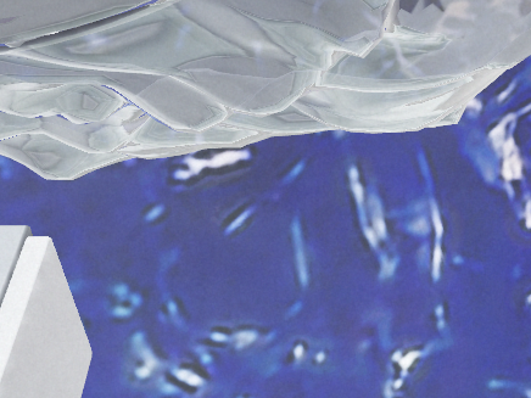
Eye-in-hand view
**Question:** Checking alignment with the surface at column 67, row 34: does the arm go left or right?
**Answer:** left

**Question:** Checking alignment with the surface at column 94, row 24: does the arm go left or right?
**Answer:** left

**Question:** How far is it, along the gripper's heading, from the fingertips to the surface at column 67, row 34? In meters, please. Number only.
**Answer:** 0.018

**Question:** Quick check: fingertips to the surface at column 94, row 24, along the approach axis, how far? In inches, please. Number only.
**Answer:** 0.7

